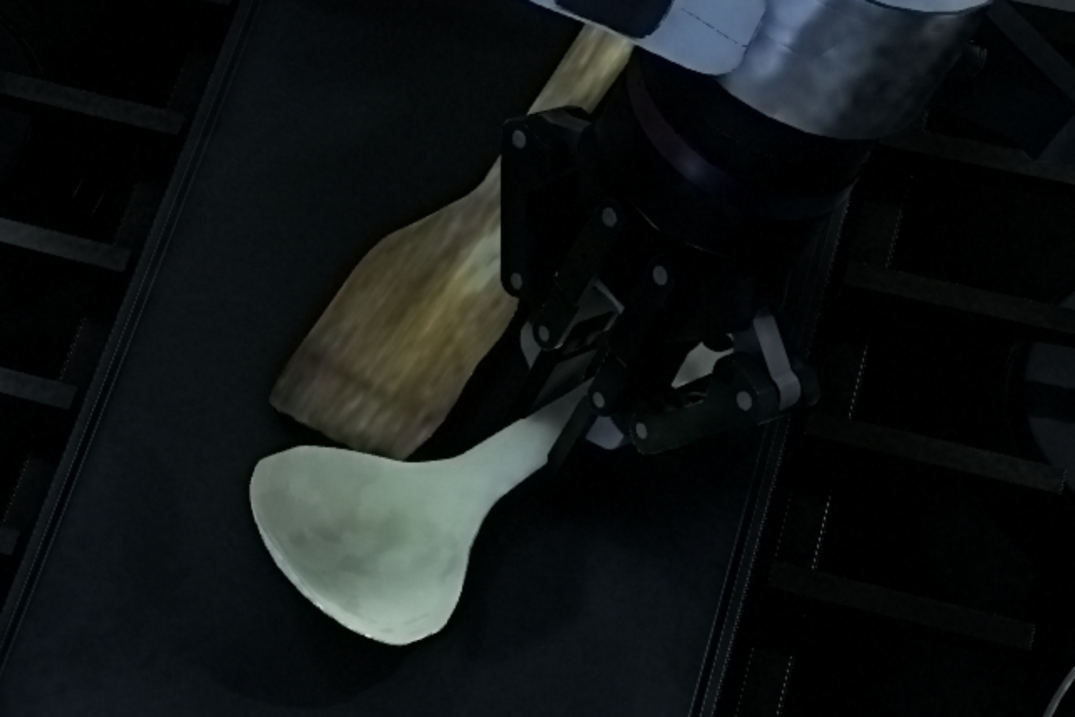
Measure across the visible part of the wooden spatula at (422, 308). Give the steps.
Real size: about 5.6 cm
Edge pixels: (359, 263), (486, 353)
Apparent size = sqrt((486 - 359)^2 + (353 - 263)^2) = 156 px
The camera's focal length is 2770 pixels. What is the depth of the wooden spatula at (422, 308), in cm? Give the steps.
Distance from the camera = focal length * real size / apparent size = 2770 * 5.6 / 156 = 99.4 cm
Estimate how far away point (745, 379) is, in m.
0.827
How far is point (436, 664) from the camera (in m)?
0.899
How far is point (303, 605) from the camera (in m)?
0.912
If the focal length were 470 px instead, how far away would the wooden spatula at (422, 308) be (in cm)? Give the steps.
Distance from the camera = focal length * real size / apparent size = 470 * 5.6 / 156 = 16.9 cm
